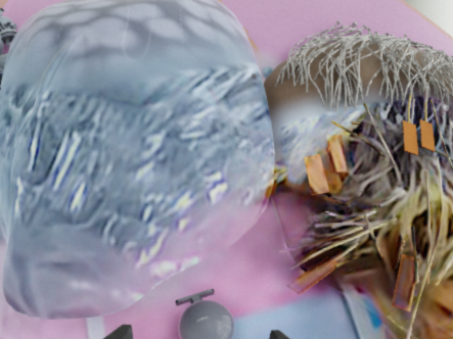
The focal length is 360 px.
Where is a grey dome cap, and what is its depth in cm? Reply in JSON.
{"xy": [213, 319], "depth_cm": 14.2}
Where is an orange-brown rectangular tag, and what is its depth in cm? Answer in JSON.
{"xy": [408, 130], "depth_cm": 17.7}
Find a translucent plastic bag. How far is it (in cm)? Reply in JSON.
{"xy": [140, 81], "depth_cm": 14.0}
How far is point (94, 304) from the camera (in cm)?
12.8
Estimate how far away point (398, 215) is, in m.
0.15
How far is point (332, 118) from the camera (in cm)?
20.0
